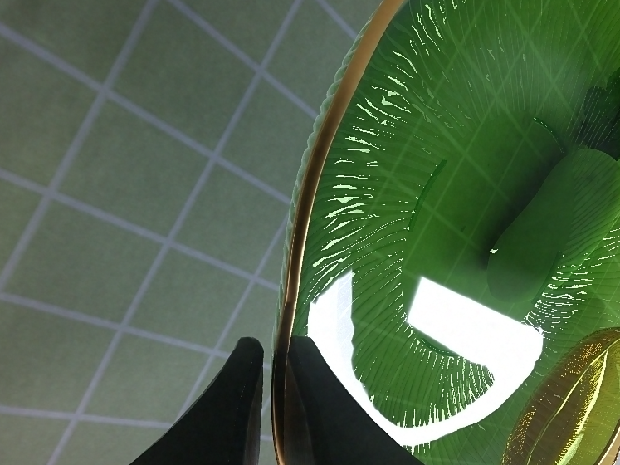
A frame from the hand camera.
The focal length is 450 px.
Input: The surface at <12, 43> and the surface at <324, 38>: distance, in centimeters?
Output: Roughly 11.9 centimeters.
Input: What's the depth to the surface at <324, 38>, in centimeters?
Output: Around 19.5 centimeters.
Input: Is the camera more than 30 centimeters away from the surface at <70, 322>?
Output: no
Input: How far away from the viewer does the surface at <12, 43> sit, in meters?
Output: The camera is 0.130 meters from the surface at <12, 43>.
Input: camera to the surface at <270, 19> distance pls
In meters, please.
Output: Estimated at 0.178 meters.
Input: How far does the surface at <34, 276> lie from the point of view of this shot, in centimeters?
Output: Roughly 15.3 centimeters from the viewpoint.
